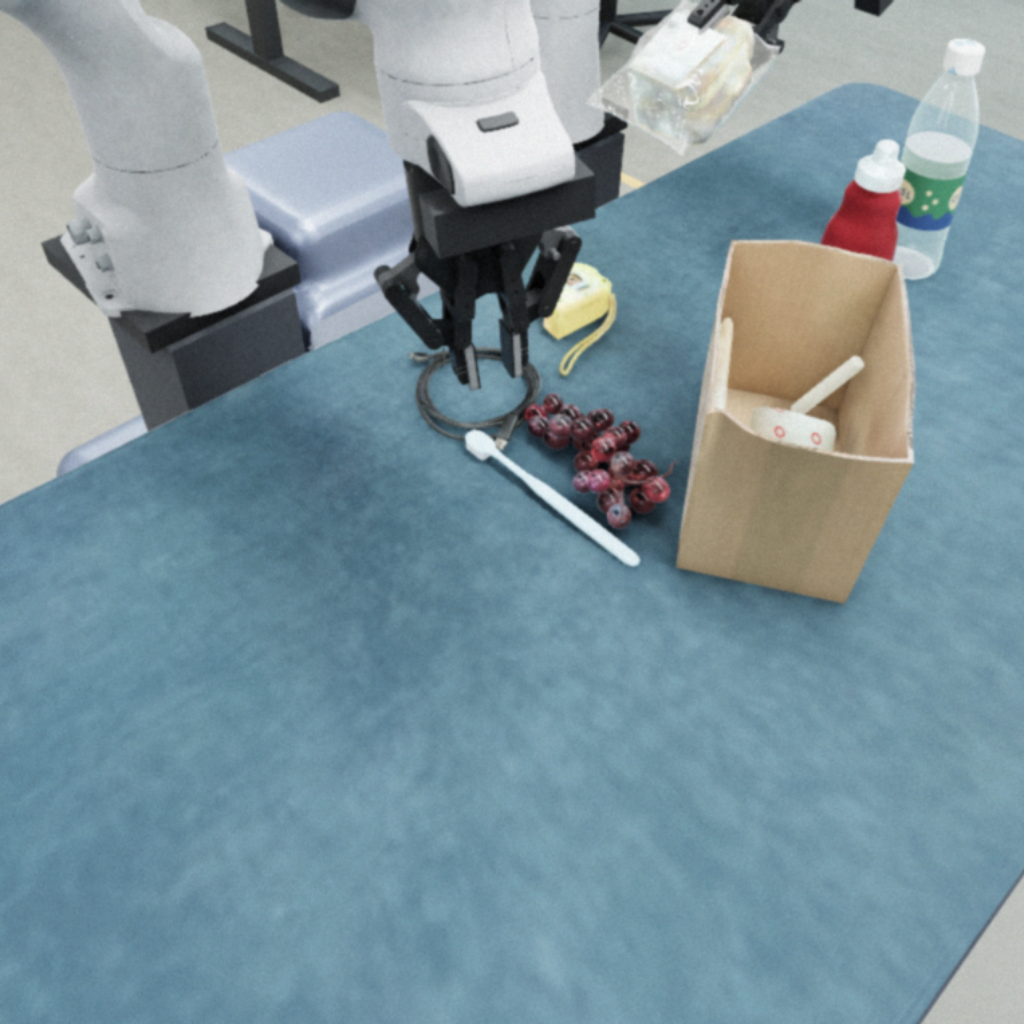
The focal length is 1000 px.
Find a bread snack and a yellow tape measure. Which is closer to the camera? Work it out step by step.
Bread snack: pixel (686, 78), depth ≈ 79.1 cm
Yellow tape measure: pixel (579, 298), depth ≈ 95.1 cm
Compare the depths: 79.1 < 95.1
Closer to the camera: bread snack
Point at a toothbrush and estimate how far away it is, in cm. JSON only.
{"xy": [480, 438], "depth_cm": 84.4}
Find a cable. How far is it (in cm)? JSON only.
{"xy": [534, 390], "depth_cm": 90.1}
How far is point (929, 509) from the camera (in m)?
0.82
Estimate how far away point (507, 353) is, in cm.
68.1
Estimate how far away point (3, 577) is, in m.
0.75
